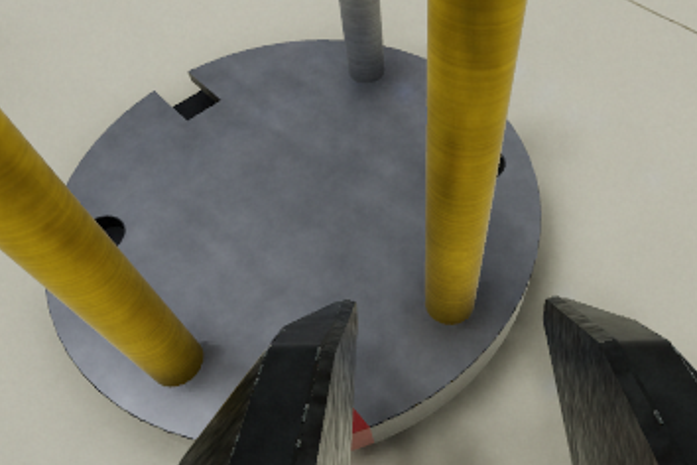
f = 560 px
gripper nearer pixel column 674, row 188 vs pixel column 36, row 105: pixel column 674, row 188
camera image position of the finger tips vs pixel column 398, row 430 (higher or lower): higher
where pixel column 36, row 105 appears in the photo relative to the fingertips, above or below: above
